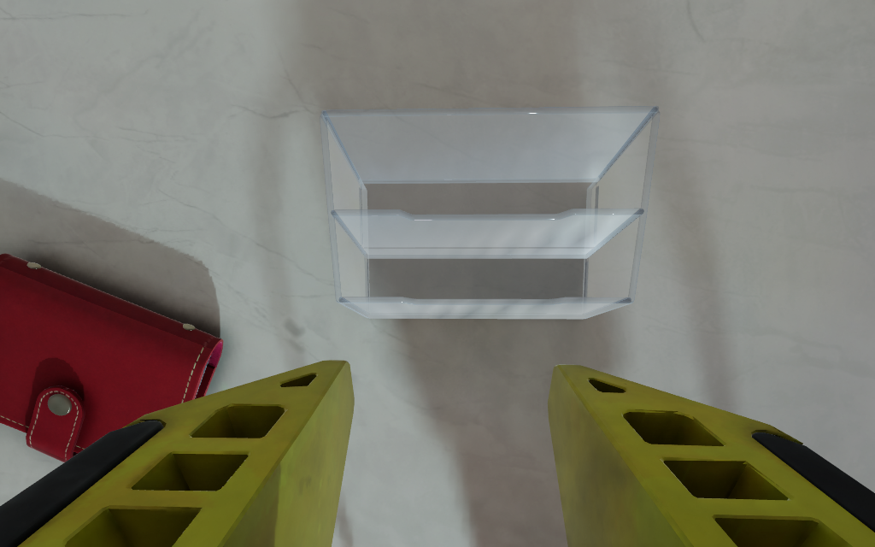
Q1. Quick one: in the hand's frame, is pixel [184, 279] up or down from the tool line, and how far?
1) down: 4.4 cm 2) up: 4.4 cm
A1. 1

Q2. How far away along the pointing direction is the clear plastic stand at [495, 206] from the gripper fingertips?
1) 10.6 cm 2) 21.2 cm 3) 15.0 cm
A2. 1

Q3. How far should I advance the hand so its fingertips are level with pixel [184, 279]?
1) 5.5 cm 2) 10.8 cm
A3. 2

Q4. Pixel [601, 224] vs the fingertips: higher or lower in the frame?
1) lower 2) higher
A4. 2

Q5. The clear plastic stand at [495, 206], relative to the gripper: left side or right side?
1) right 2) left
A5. 1

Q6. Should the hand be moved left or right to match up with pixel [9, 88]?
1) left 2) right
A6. 1

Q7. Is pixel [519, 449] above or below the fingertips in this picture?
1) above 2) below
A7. 2

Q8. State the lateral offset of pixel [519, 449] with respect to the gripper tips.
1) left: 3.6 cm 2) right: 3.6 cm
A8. 2

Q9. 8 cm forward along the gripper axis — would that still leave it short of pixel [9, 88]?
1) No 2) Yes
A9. 2

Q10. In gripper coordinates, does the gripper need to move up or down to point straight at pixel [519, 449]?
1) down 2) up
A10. 1

